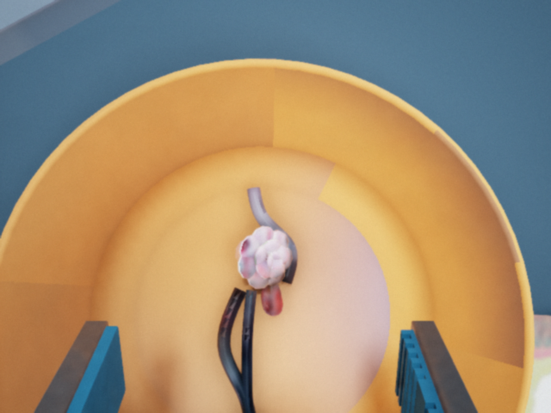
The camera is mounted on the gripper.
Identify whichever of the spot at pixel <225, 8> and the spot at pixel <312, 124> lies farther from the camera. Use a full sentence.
Of the spot at pixel <225, 8> and the spot at pixel <312, 124>, the more remote from the camera is the spot at pixel <225, 8>.

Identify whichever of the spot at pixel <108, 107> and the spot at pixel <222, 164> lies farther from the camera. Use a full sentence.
Of the spot at pixel <108, 107> and the spot at pixel <222, 164>, the more remote from the camera is the spot at pixel <222, 164>.

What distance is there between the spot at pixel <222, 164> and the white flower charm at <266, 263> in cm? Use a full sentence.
The Euclidean distance from the spot at pixel <222, 164> to the white flower charm at <266, 263> measures 4.7 cm.

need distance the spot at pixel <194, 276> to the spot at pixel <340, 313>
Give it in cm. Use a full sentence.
A string stretched from the spot at pixel <194, 276> to the spot at pixel <340, 313> would measure 6.4 cm.

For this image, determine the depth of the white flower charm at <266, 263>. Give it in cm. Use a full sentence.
Looking through the camera, the white flower charm at <266, 263> is about 24.0 cm away.

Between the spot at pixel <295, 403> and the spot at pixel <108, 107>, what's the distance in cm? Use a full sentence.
The straight-line distance between the spot at pixel <295, 403> and the spot at pixel <108, 107> is 14.1 cm.

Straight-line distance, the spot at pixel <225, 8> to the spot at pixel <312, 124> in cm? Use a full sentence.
The 3D distance between the spot at pixel <225, 8> and the spot at pixel <312, 124> comes to 8.6 cm.

